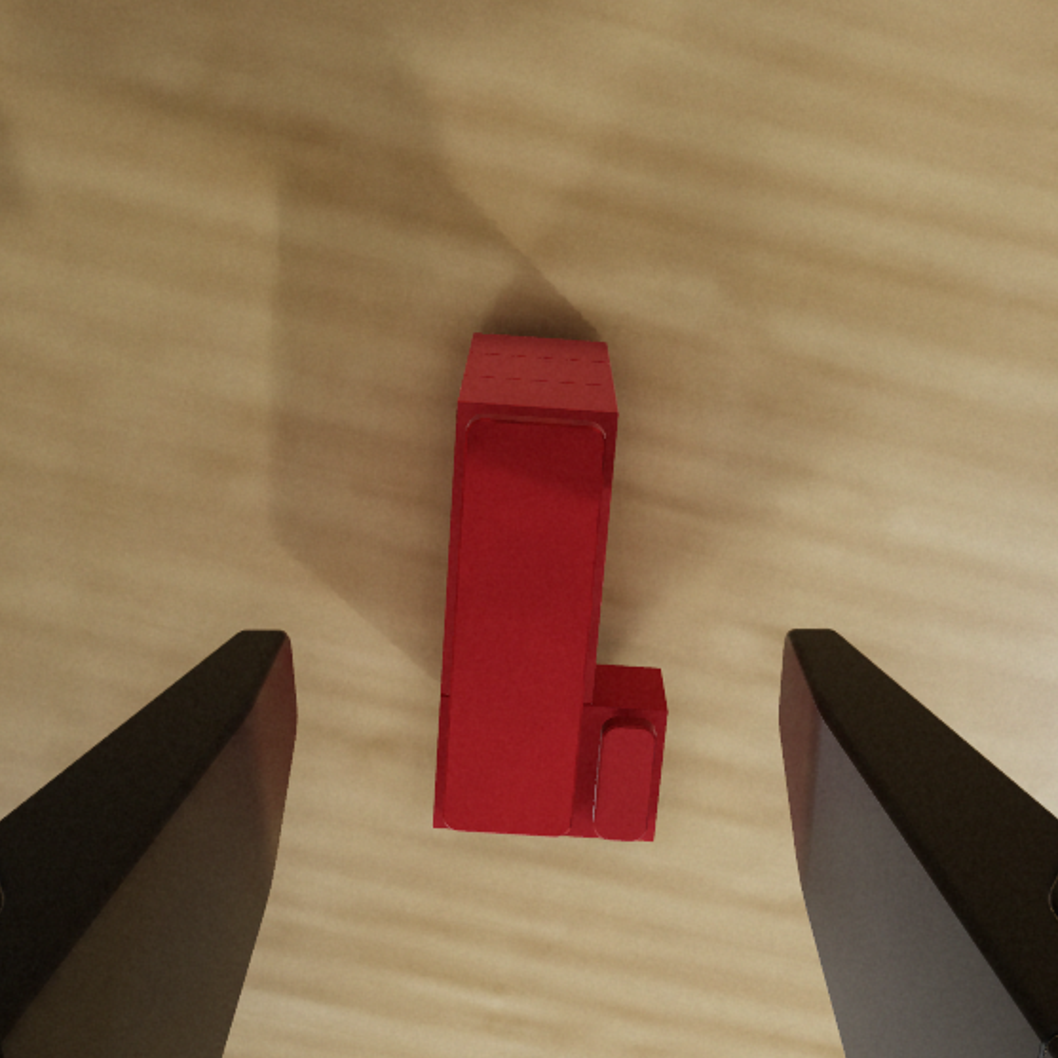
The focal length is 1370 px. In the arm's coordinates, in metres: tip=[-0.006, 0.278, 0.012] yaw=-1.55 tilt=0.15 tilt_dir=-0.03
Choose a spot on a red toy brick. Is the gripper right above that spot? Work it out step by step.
Red toy brick: pixel (555, 707)
Going straight down, the gripper lands at: (539, 596)
Offset right in the picture ≈ 0.001 m
Offset up in the picture ≈ -0.012 m
Picture right, in the arm's axes = (cos(yaw), sin(yaw)) = (cos(-1.55), sin(-1.55)) = (0.021, -1.000)
Picture up, in the arm's axes = (-sin(yaw), cos(yaw)) = (1.000, 0.021)
Move = offset right × picture right + offset up × picture up = 0.001 × (0.021, -1.000) + (-0.012) × (1.000, 0.021) = (-0.012, -0.001) m
New position = tip + move = (-0.006, 0.278) + (-0.012, -0.001) = (-0.018, 0.277) m
Length of the move = √((-0.012)² + (-0.001)²) = 0.012 m
Lined up (within 0.02 m)? 0.012 < 0.02, so yes
